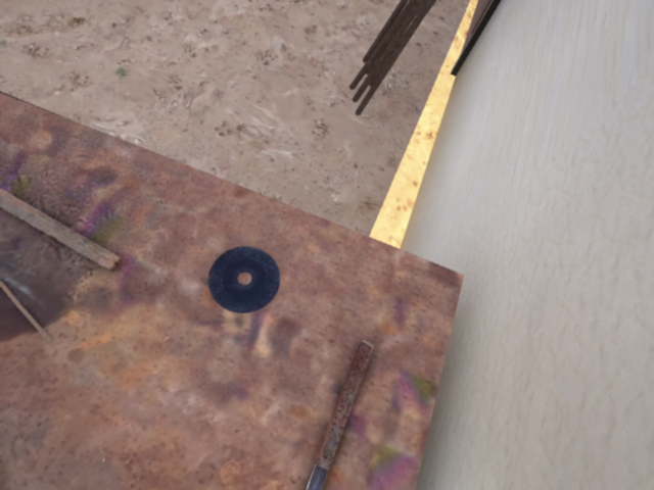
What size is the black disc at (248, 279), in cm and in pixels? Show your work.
Real span: about 11.1 cm
Opposite edges: (208, 279), (279, 279)
Span in the image = 279 - 208 = 71 px
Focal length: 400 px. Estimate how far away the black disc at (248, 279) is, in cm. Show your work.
Depth = focal length * real span / span in the image = 400 * 11.1 / 71 = 62.5 cm
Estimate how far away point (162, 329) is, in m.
0.590
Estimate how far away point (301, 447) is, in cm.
55.3
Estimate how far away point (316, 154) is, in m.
1.790
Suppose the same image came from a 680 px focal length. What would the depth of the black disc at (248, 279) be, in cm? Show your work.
Depth = focal length * real span / span in the image = 680 * 11.1 / 71 = 106.3 cm
